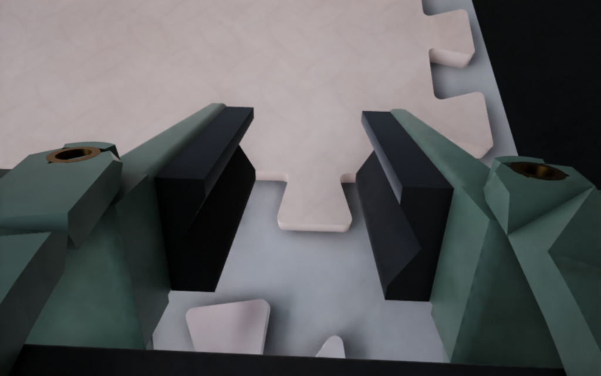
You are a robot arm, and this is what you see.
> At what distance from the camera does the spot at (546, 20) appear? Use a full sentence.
In camera coordinates, the spot at (546, 20) has a depth of 397 millimeters.
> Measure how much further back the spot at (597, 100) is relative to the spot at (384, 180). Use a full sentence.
The camera's distance to the spot at (597, 100) is greater than its distance to the spot at (384, 180) by 271 millimeters.
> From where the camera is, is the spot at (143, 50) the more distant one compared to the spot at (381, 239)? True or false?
true
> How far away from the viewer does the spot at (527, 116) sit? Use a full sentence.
Along the camera's viewing axis, the spot at (527, 116) is 349 millimeters out.
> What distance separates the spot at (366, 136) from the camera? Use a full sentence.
From where the picture was taken, the spot at (366, 136) is about 144 millimeters away.
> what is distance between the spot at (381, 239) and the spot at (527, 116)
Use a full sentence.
The spot at (381, 239) and the spot at (527, 116) sit about 352 millimeters from each other.
